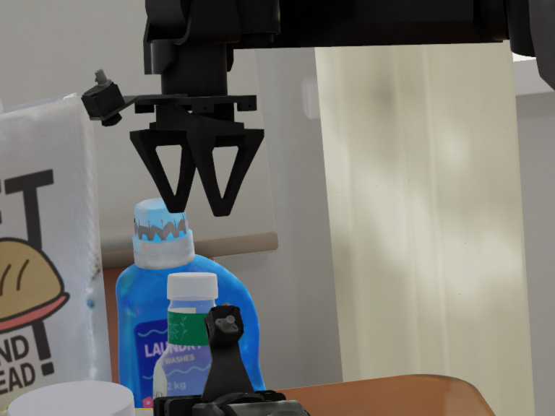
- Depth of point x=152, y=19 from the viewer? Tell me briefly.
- Maybe 6.2 feet.
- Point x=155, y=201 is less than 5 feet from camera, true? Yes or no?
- no
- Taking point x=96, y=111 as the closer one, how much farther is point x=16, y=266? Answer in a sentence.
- I'd say 1.4 feet.
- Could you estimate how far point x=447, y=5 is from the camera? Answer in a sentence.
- It's roughly 6.6 feet from the lens.
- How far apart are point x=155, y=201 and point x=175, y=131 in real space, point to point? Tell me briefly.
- About 1.1 feet.
